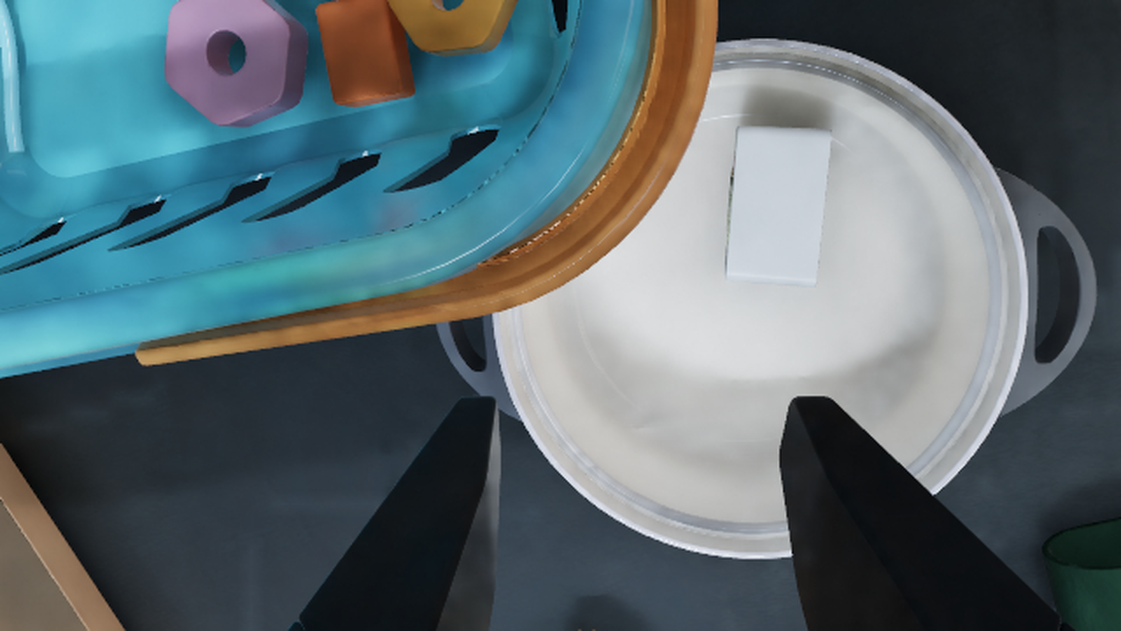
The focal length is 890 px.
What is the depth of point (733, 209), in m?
0.209
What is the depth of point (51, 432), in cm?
29.5
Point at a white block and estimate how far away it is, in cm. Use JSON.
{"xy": [769, 218], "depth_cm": 20.8}
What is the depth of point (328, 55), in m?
0.244
